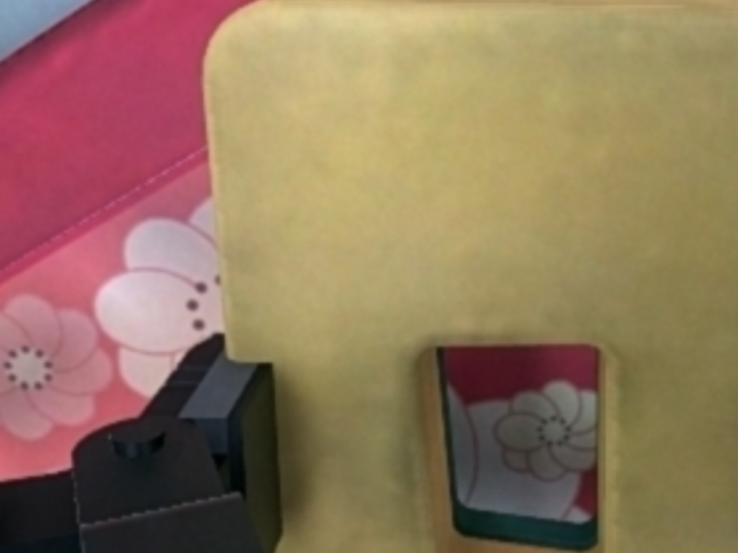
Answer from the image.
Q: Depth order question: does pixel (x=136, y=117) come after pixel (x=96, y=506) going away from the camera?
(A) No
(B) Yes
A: B
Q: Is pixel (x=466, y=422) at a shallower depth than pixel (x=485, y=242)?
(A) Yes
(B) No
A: B
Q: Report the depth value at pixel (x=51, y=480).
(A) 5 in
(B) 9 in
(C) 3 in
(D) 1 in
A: A
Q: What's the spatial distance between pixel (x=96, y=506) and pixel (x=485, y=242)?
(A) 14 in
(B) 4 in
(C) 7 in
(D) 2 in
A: D
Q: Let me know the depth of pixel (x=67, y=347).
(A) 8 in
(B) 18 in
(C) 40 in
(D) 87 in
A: A
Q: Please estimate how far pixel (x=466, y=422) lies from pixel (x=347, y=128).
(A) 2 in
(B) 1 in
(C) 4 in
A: C
